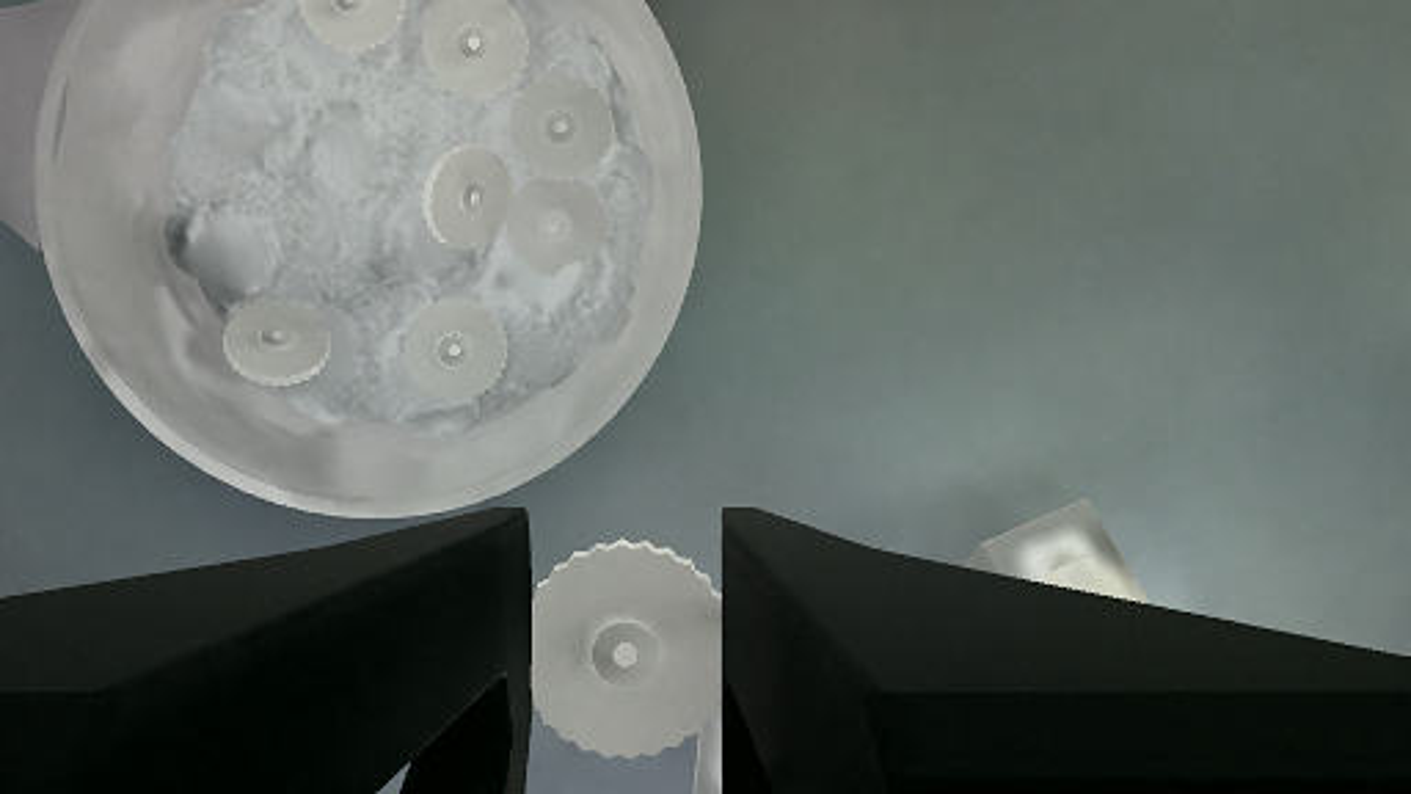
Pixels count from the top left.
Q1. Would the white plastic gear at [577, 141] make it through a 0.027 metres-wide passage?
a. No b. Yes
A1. b

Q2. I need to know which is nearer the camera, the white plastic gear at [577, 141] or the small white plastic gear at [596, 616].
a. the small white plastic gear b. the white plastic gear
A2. a

